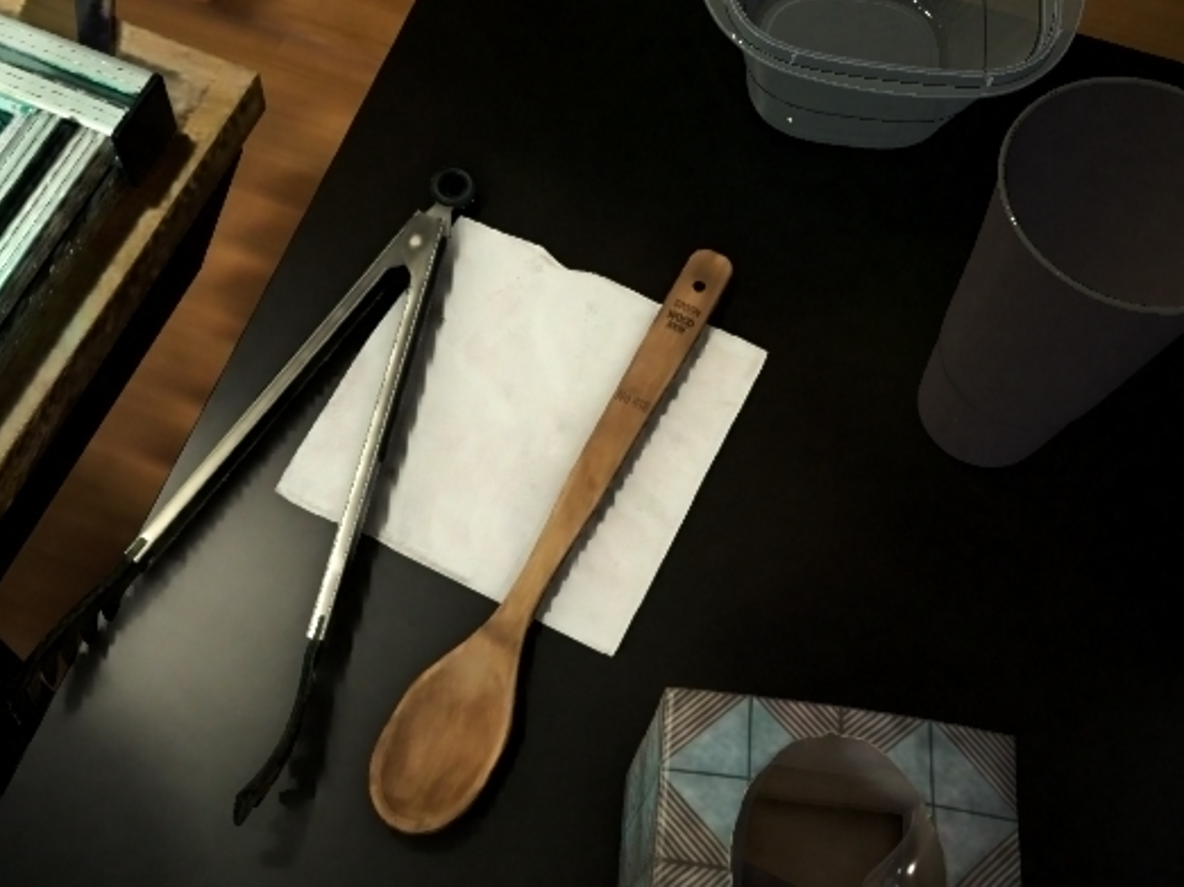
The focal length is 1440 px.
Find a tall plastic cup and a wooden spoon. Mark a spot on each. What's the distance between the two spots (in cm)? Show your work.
Tall plastic cup: at (1039, 352), depth ≈ 53.0 cm
Wooden spoon: at (479, 677), depth ≈ 58.9 cm
Offset across the image ≈ 24.3 cm
Depth offset = 58.9 - 53.0 = 5.9 cm
Straight-line distance = √(offset across the image² + depth offset²) = √(24.3² + 5.9²) = 25.0 cm
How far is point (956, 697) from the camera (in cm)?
59.6
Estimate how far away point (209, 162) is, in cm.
65.9
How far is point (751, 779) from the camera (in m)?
0.450
